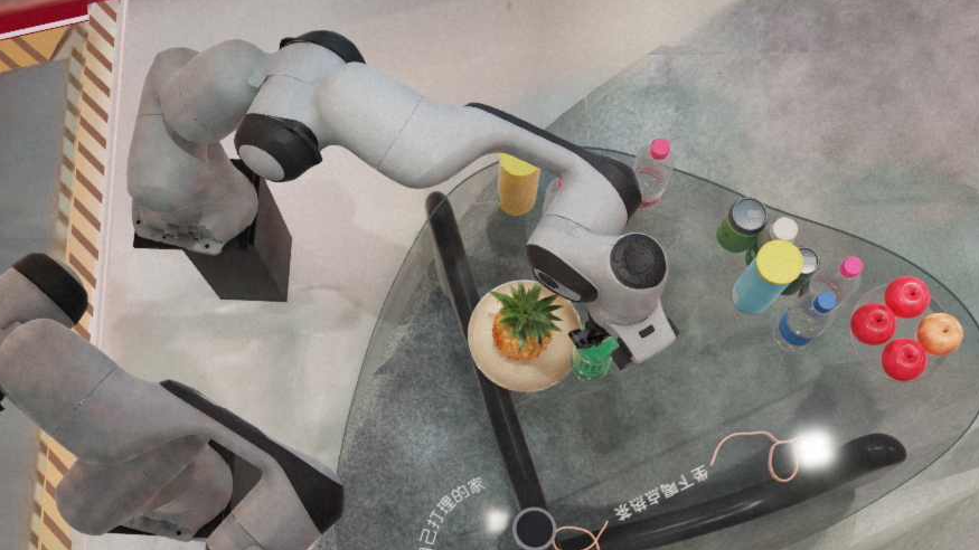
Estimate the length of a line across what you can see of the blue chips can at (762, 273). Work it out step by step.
Real size ≈ 7.0 cm
Edges: (750, 262), (781, 292)
Apparent size = √((781 - 750)² + (292 - 262)²) = 43 px
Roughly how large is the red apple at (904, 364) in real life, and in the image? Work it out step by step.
Real size ≈ 7.0 cm
Edges: (904, 337), (904, 380)
Apparent size = 380 - 337 = 43 px
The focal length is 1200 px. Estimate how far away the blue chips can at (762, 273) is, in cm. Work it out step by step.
Depth = focal length × real size / apparent size = 1200 × 7.0 / 43 = 195.3 cm
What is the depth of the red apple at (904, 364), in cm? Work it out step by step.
Depth = focal length × real size / apparent size = 1200 × 7.0 / 43 = 195.3 cm
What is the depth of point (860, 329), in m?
1.963
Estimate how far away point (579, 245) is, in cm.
147.6
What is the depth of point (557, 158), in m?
1.515
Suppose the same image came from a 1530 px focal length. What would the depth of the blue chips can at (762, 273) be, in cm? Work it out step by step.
Depth = focal length × real size / apparent size = 1530 × 7.0 / 43 = 249.1 cm
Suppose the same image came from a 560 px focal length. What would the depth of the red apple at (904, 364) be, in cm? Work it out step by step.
Depth = focal length × real size / apparent size = 560 × 7.0 / 43 = 91.2 cm
